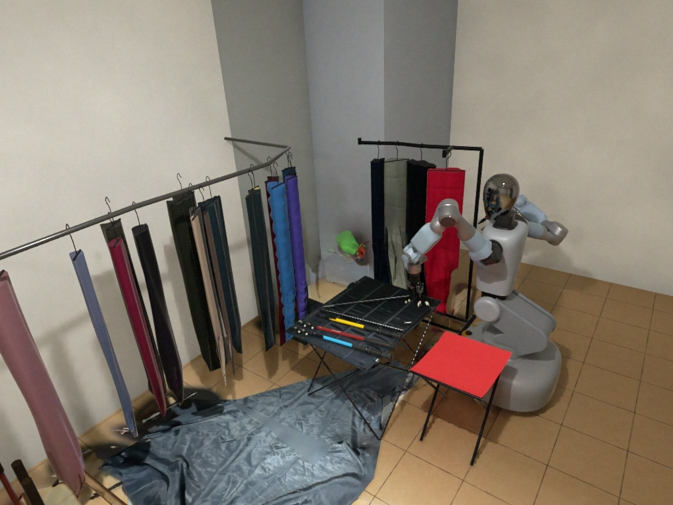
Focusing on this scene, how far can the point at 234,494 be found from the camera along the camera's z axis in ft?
6.785

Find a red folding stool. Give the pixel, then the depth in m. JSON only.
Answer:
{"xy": [455, 367], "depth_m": 2.208}

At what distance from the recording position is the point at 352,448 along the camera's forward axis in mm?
2303

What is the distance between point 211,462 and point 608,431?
2.056 metres

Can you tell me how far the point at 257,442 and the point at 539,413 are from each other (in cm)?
153.8

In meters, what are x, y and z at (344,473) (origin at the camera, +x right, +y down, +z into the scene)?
(0.036, 1.058, 2.165)

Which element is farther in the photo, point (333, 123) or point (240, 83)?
point (333, 123)

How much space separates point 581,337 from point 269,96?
8.764 feet

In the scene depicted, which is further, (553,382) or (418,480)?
(553,382)

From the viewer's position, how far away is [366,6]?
2805 mm

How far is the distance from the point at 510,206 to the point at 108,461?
2411 mm

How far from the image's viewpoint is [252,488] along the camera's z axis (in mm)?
2114

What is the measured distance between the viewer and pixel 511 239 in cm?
221.6

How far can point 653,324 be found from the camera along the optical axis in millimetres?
3159

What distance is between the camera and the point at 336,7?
2.925 metres

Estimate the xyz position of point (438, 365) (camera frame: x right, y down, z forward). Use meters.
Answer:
(0.502, 0.558, 2.231)

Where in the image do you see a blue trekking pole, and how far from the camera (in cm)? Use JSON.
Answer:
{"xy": [354, 346], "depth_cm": 223.7}

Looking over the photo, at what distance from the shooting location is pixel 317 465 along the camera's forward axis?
222.4 centimetres

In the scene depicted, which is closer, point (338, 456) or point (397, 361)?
point (338, 456)
